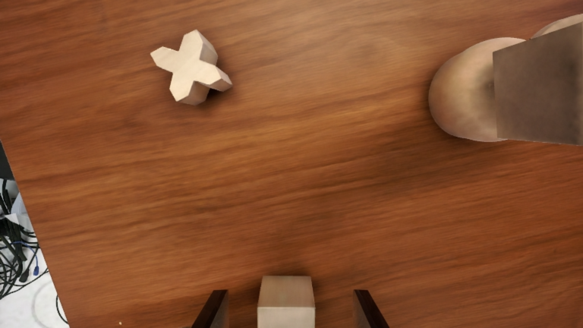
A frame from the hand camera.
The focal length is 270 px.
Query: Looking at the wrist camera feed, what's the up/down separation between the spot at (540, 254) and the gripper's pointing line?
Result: Up 16 millimetres.
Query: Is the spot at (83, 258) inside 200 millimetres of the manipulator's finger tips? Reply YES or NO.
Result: YES.
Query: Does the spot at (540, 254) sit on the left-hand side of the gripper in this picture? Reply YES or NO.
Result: NO.
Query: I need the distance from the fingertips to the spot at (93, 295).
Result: About 124 millimetres.
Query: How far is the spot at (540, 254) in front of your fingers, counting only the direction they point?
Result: About 24 millimetres.
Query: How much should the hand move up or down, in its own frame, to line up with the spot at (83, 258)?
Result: Up 13 millimetres.
